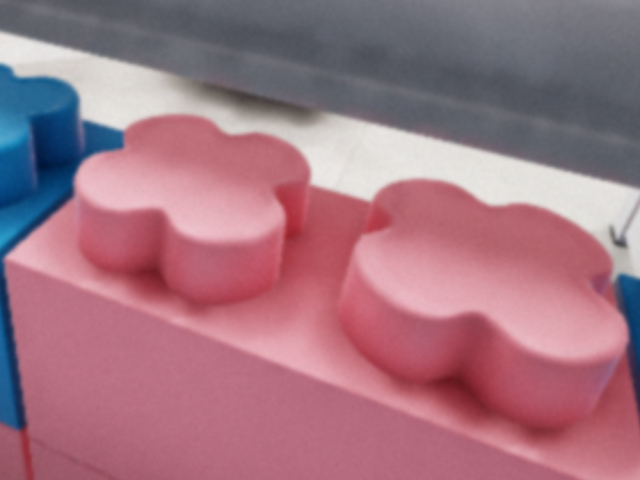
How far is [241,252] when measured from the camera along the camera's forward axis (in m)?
0.28

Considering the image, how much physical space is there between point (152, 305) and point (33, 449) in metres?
0.18

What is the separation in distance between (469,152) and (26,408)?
2.988 feet

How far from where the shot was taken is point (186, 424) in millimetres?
325

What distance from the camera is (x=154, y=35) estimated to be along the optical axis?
14.8 centimetres

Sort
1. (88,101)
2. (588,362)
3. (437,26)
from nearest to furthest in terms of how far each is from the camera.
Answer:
(437,26), (588,362), (88,101)

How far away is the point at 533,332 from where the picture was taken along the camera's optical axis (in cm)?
27.0

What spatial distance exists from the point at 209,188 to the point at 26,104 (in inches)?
5.60

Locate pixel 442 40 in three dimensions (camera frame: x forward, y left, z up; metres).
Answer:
(0.131, -0.025, 0.043)

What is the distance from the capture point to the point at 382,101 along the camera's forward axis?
0.14 metres

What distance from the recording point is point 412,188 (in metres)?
0.34

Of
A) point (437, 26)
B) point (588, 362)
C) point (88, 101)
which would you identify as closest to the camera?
point (437, 26)

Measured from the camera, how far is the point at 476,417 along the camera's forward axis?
0.916ft

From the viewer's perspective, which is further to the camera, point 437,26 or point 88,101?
point 88,101

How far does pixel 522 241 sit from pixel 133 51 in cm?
22.8

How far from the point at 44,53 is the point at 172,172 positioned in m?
1.06

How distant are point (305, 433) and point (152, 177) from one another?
0.475 ft

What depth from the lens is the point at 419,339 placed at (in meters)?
0.27

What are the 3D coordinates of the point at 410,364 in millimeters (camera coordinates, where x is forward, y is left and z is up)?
(280, -36, -51)

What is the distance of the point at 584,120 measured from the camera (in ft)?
0.45

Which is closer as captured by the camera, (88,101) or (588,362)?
(588,362)

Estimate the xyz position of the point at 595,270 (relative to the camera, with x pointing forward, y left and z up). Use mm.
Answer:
(309, -123, -11)

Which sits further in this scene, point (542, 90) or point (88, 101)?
point (88, 101)
